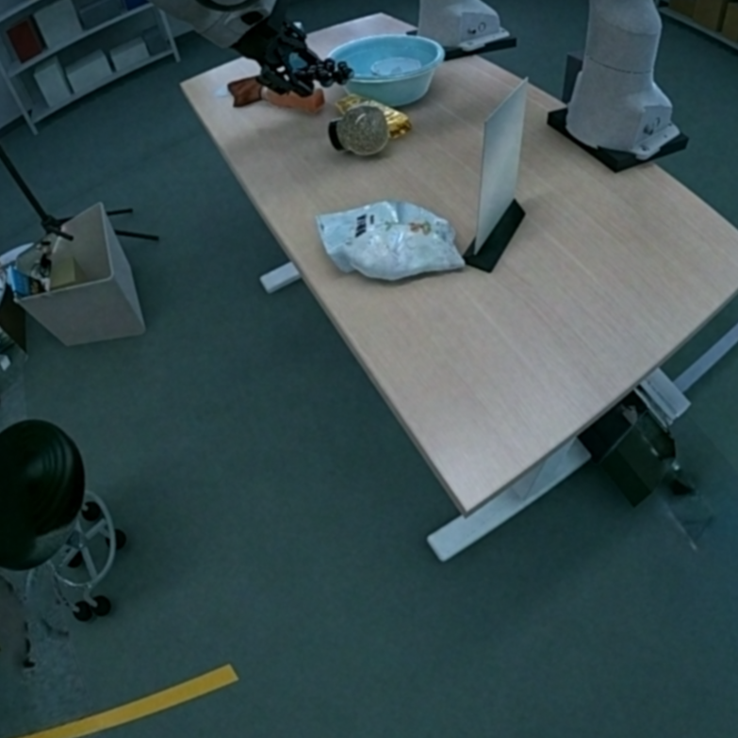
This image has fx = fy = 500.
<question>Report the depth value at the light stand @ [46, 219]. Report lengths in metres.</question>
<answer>Approximately 1.485 meters.</answer>
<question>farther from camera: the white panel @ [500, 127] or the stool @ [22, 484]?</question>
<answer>The stool.</answer>
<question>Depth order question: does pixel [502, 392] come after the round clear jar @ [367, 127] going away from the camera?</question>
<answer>No.</answer>
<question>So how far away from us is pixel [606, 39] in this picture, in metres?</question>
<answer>Approximately 0.551 meters.</answer>
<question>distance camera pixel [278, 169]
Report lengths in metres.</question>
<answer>Approximately 0.768 meters.</answer>
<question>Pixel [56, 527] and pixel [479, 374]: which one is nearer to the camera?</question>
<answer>Pixel [479, 374].</answer>
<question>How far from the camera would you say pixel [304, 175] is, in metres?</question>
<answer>Approximately 0.748 meters.</answer>
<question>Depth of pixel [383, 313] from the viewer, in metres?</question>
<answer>Approximately 0.578 meters.</answer>
